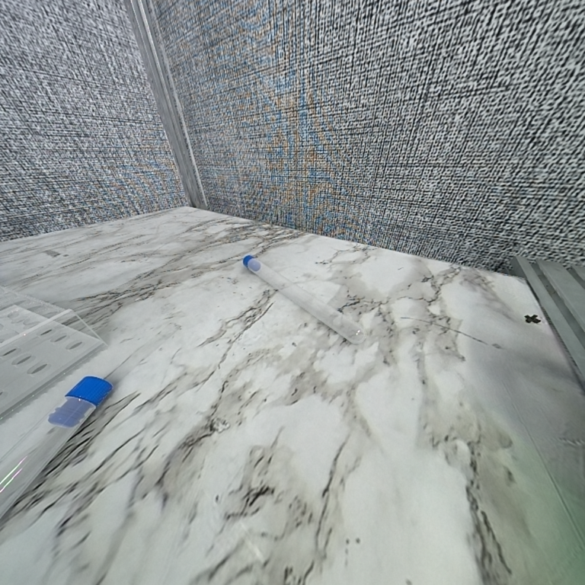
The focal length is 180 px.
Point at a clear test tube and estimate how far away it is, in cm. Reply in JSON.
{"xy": [69, 419], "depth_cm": 8.8}
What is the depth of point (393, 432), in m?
0.091
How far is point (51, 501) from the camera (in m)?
0.075
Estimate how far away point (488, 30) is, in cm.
18.0
